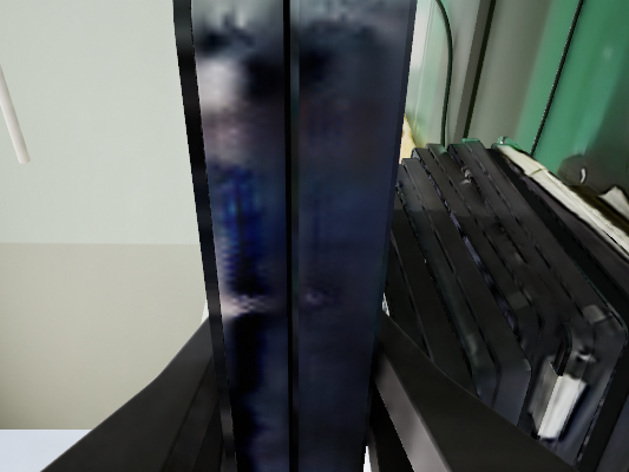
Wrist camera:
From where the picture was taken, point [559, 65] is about 0.54 m away.
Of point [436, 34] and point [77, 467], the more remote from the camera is point [436, 34].
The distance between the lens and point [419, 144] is 1.18 m.
